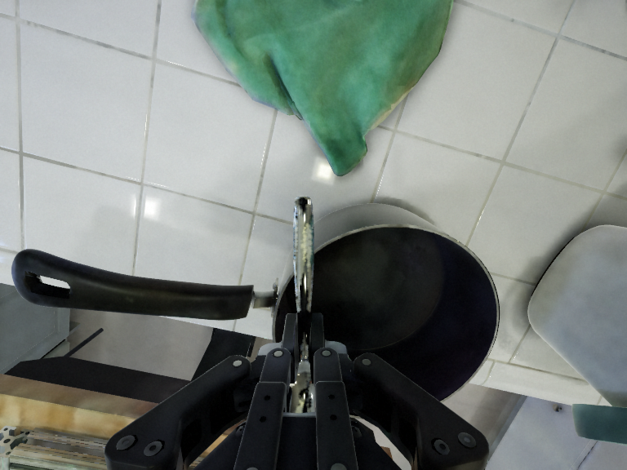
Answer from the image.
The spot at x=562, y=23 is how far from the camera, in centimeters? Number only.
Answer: 25.4
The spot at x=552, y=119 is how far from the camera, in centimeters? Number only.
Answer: 27.7
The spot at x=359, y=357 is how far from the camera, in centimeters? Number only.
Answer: 14.0
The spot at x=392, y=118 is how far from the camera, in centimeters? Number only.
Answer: 27.4
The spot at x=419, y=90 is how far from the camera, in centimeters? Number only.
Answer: 26.7
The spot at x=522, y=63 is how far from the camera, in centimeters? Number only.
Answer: 26.3
